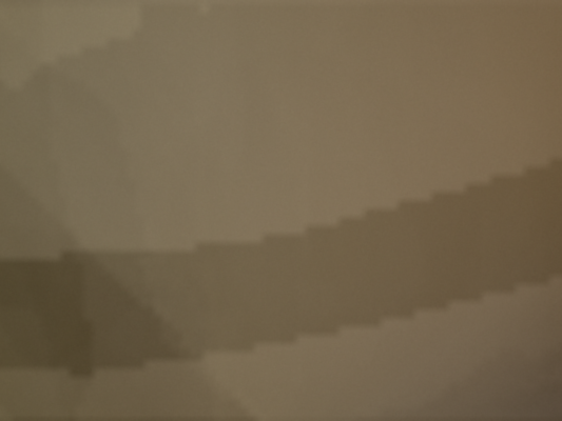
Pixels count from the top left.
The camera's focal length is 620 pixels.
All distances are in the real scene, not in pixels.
How much is the distance from pixel (26, 183) to pixel (119, 288)? Tell me briefly. -> Straight-line distance, pixel (26, 183) to pixel (119, 288): 1.8 cm.
Report the depth value at pixel (410, 342). Tell me briefly. -> Along the camera's viewing axis, pixel (410, 342) is 8.4 cm out.
Say the depth of pixel (119, 288). Tell me briefly. -> The camera depth at pixel (119, 288) is 8.1 cm.
What is the distance between pixel (18, 193) and pixel (410, 342), measured point to point? Tell me briefly. -> Pixel (18, 193) and pixel (410, 342) sit about 5.5 cm from each other.
Give the depth of pixel (463, 221) relative to the camera. Tell me briefly. -> The camera's distance to pixel (463, 221) comes out to 7.8 cm.
Work out how far pixel (215, 93) is from pixel (463, 221). Tell me briefly. -> The estimated distance from pixel (463, 221) to pixel (215, 93) is 3.5 cm.
Tell me the distance between the camera and pixel (408, 127). Tell me briefly. -> The image puts pixel (408, 127) at a depth of 7.4 cm.
